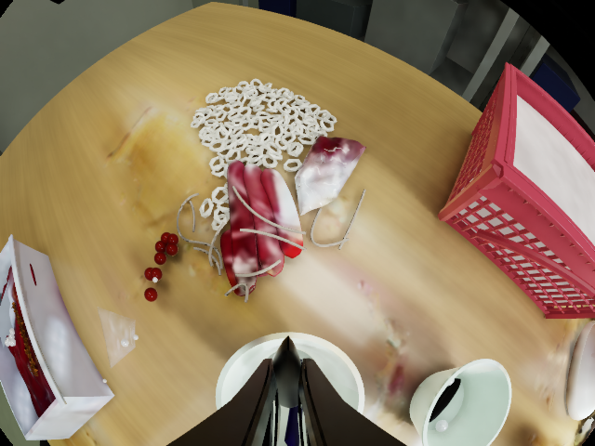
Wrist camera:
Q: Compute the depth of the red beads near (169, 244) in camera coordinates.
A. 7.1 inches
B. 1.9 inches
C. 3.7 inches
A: A. 7.1 inches
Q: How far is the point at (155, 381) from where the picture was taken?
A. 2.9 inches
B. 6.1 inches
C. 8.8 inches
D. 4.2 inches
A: B. 6.1 inches
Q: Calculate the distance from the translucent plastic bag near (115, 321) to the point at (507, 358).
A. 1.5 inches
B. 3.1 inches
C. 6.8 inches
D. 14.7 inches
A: D. 14.7 inches
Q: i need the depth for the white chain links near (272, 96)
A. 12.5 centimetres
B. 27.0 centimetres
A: B. 27.0 centimetres
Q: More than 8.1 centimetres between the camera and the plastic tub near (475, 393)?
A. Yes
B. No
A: A. Yes
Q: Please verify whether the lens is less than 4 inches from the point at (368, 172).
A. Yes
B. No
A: B. No
